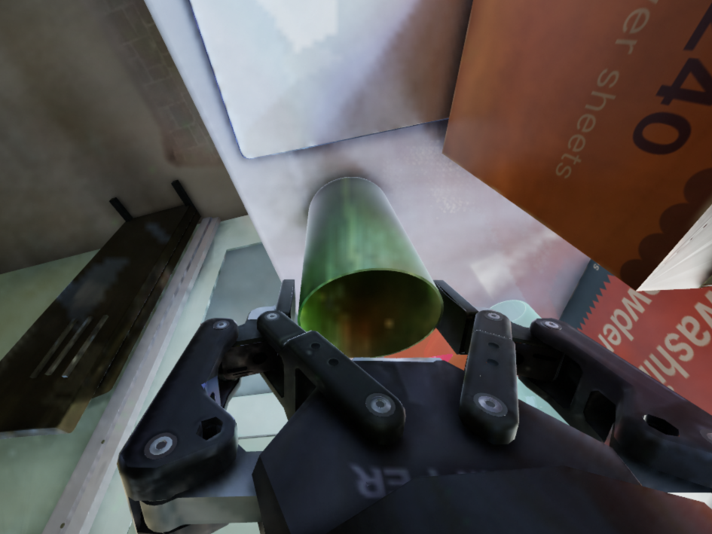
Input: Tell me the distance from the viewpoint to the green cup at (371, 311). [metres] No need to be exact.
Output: 0.19 m
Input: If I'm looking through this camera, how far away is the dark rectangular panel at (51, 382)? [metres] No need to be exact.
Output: 0.57 m
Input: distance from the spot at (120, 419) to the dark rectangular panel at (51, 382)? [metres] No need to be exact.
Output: 0.18 m
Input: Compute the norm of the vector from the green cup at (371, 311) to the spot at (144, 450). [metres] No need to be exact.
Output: 0.14 m
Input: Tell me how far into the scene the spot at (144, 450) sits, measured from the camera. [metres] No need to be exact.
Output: 0.06 m
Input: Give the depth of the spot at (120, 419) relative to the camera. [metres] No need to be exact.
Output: 0.60 m
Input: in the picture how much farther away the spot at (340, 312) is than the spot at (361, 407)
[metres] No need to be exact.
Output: 0.11 m
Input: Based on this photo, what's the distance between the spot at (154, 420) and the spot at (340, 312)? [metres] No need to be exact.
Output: 0.13 m
